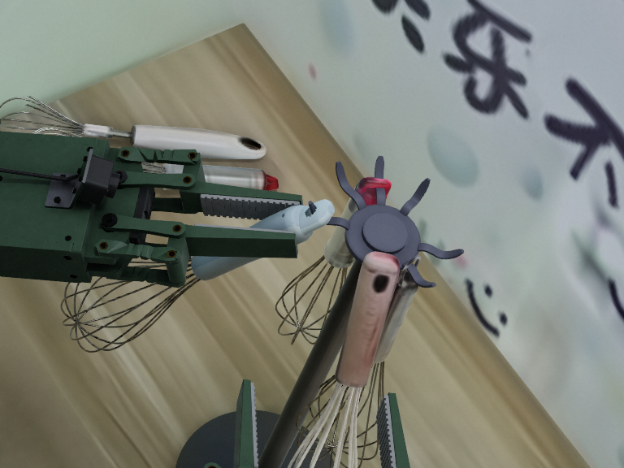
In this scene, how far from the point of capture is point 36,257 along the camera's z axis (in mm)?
1269

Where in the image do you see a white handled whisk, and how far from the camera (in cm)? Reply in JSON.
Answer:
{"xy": [160, 137], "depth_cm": 173.9}

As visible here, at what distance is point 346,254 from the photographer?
1.370 m

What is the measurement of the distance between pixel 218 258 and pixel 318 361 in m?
0.136

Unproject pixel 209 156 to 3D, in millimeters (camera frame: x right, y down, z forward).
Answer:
(-94, -71, 1757)

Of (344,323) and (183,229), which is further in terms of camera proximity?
(344,323)

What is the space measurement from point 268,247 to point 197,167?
0.077 m

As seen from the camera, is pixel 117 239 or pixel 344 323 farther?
pixel 344 323

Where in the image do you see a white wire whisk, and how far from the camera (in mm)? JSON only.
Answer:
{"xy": [348, 371], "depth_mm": 1293}

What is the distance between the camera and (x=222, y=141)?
175.5cm

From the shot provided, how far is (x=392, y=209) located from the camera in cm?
128.6

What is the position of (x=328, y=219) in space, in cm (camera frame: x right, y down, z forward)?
(1.1, -0.9, 125.5)

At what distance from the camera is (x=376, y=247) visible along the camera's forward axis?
126.1 centimetres

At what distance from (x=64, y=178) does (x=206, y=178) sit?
45.1 centimetres

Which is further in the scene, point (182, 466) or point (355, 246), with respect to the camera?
point (182, 466)

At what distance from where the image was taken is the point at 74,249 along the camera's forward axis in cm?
125.8

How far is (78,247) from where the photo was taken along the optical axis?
4.128 ft

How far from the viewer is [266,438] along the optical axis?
1617 mm

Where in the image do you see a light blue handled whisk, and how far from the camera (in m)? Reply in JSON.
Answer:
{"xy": [210, 267], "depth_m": 1.320}

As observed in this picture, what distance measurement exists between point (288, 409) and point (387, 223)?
255 millimetres
